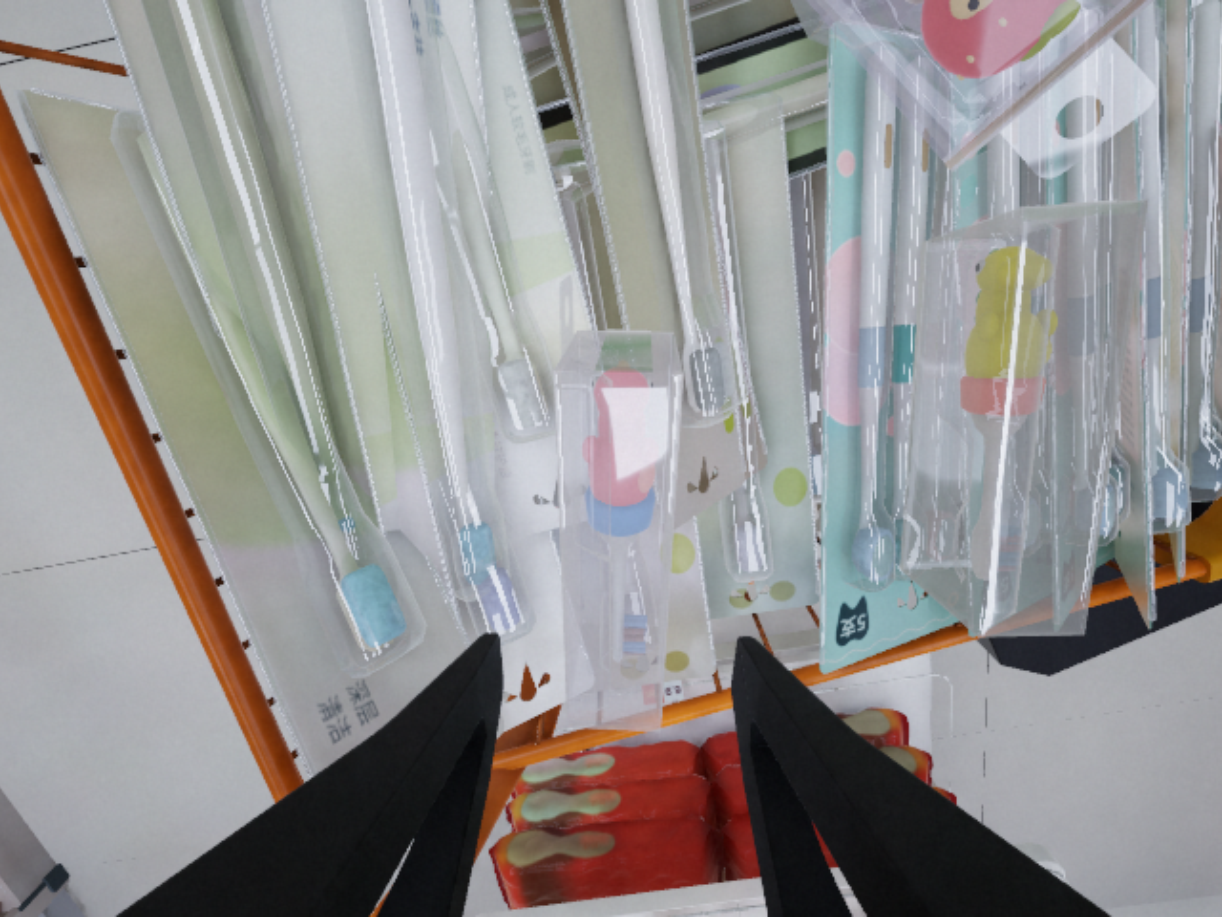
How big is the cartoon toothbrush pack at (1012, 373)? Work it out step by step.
Physical span ≈ 12.0 cm
Opposite edges: (974, 634), (1037, 206)
Apparent span = √((1037 − 974)² + (634 − 206)²) = 433 px
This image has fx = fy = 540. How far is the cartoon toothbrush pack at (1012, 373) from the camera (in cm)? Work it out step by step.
Distance from the camera = focal length × physical span ÷ apparent span = 540 × 12.0 ÷ 433 = 15.0 cm
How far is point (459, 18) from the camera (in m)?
0.148
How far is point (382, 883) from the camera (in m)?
0.056
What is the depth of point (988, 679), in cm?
118.8
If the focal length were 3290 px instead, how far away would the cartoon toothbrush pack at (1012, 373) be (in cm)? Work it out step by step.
Distance from the camera = focal length × physical span ÷ apparent span = 3290 × 12.0 ÷ 433 = 91.2 cm
